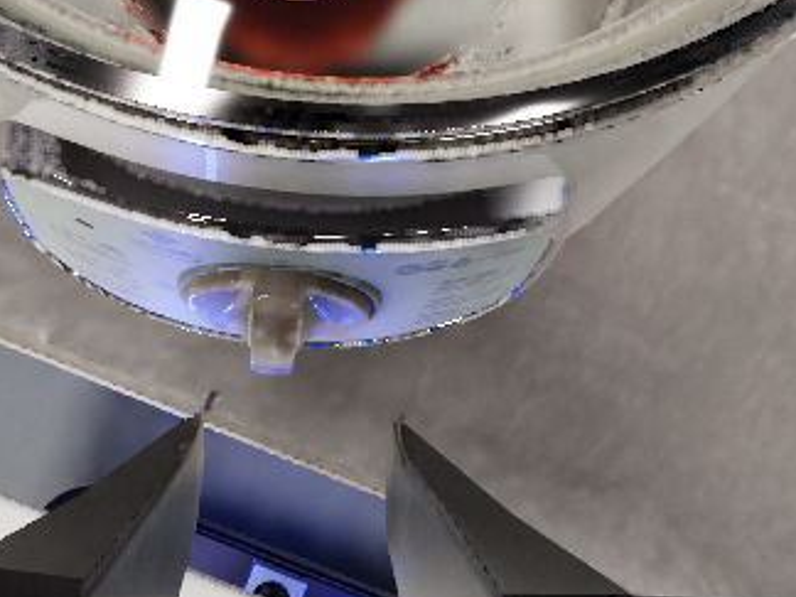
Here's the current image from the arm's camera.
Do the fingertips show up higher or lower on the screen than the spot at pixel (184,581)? Higher.
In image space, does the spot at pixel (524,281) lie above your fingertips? Yes.
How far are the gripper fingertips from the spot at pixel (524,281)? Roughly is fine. 0.07 metres.
